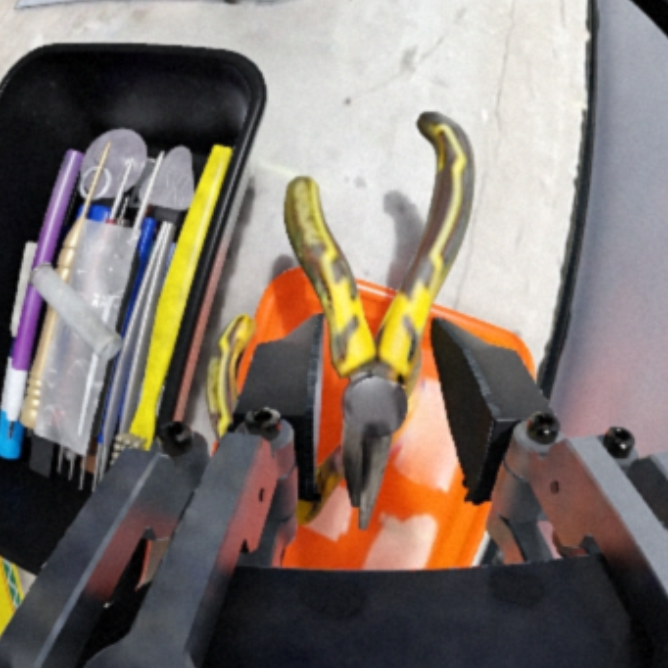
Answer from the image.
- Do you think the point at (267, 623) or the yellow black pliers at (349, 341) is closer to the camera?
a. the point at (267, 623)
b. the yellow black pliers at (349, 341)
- a.
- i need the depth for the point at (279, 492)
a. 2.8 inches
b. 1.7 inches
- a.
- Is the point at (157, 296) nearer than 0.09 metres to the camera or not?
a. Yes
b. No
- b.
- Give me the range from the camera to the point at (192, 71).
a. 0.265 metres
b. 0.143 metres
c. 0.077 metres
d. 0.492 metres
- b.
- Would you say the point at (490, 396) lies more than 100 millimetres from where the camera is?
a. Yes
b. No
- b.
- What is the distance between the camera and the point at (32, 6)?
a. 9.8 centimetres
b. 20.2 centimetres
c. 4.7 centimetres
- b.
